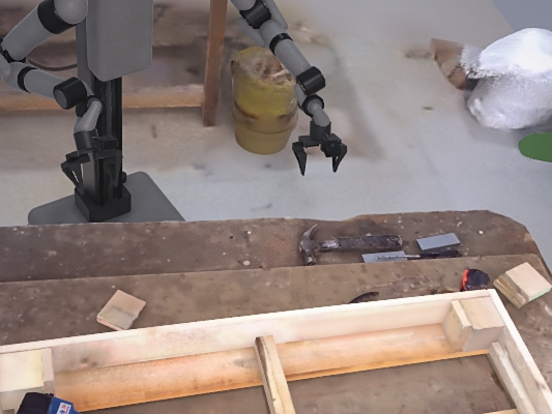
I'm wondering how far the point at column 99, row 12 is from the grey rectangular block @ column 445, row 238.
Answer:
1.06 m.
I'm wondering how far the pale wooden block @ column 123, row 313 is from the point at column 510, row 276.
Answer:
0.88 m.
I'm wondering how far the point at column 446, row 303 is from the point at column 90, row 150.
Answer:
0.90 m.
I'm wondering how far the point at column 122, row 385 is from the point at column 308, row 314.
Answer:
0.39 m.
Estimate the distance from the camera to the grey rectangular block @ column 445, row 238.
Answer:
2.08 m.
